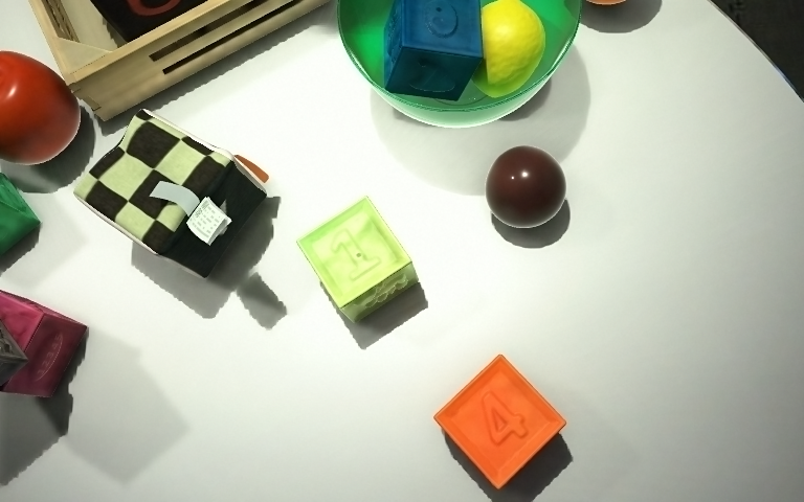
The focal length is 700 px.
Any idea how far the orange cube near 474,417 is from the small light green block near 348,253?

about 4.9 inches

Determine the physical width of the orange cube near 474,417.

about 2.1 inches

Determine whether the small light green block near 348,253 is narrower than 3.4 inches. Answer yes or no.

yes

In this picture, how far from the camera is the orange cube near 474,417?

about 15.8 inches

